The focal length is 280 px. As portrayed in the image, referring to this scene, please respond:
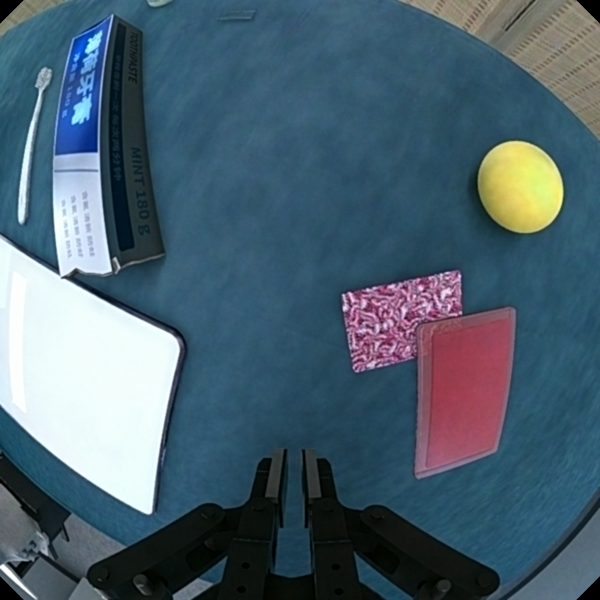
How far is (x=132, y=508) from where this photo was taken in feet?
0.665

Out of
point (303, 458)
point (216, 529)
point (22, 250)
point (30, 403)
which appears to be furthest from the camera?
point (30, 403)

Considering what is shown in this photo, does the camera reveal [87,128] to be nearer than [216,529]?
No

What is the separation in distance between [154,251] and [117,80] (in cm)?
14.1

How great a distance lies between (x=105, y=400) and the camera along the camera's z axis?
0.186m

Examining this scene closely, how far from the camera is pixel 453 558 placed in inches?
2.06

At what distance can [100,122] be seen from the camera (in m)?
0.123

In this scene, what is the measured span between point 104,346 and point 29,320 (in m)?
0.108

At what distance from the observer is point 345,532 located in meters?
0.072

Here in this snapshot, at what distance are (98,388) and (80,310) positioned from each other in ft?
0.218

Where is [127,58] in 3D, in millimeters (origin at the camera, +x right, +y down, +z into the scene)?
(-141, -198, 137)

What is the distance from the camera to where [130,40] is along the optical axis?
0.448ft

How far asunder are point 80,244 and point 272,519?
6.85 inches

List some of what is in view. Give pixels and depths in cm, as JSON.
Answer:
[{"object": "yellow ball", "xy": [510, 198], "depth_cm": 12.4}, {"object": "white board", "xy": [91, 417], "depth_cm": 18.9}, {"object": "pink card", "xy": [377, 318], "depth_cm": 17.7}, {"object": "white toothbrush", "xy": [24, 179], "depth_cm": 16.3}, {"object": "red card case", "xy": [462, 351], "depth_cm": 17.1}]

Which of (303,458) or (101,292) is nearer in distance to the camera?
(303,458)

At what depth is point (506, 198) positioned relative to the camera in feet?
0.415

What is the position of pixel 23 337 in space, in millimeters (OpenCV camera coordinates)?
(-276, 38, 182)

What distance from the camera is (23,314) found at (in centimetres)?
18.0
